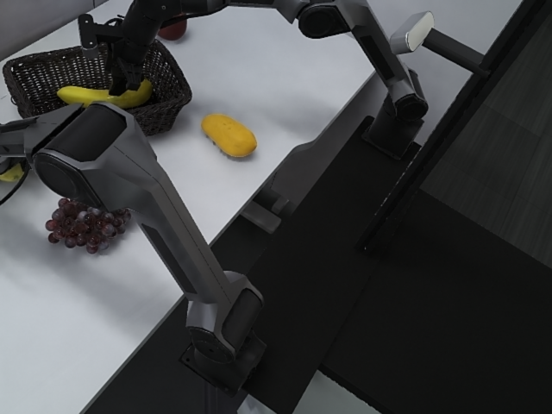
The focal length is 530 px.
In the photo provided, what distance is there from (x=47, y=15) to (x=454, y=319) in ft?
3.30

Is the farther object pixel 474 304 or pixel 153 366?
pixel 153 366

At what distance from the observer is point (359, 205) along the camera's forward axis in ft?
3.37

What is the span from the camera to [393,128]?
1.07 m

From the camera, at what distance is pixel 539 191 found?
2.32 metres

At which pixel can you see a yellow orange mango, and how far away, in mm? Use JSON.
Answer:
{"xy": [241, 137], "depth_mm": 1012}

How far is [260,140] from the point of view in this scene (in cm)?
108.9

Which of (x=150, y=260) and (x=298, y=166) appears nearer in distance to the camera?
(x=150, y=260)

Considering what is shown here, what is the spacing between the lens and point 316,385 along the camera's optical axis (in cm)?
89.9

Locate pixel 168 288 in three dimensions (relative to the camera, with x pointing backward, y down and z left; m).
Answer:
(-0.859, 0.132, 0.174)

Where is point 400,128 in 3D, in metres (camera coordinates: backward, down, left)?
(-1.067, -0.159, -0.251)

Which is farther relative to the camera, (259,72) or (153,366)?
(153,366)

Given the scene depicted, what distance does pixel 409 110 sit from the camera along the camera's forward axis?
101.7 centimetres

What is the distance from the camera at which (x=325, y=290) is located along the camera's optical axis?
904 millimetres

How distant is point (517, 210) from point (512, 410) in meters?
1.53

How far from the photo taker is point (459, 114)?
2.243 feet

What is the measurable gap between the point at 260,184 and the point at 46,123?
0.52 meters

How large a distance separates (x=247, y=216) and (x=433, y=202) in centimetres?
88.0
